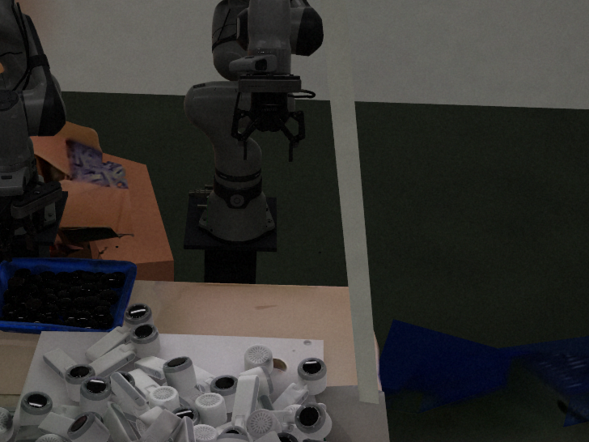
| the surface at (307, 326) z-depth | 2.5 meters |
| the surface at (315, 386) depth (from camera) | 2.2 meters |
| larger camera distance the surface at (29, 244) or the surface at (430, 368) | the surface at (430, 368) |
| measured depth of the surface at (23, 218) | 2.3 meters |
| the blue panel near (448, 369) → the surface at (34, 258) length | 1.4 meters |
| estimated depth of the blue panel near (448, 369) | 3.4 meters |
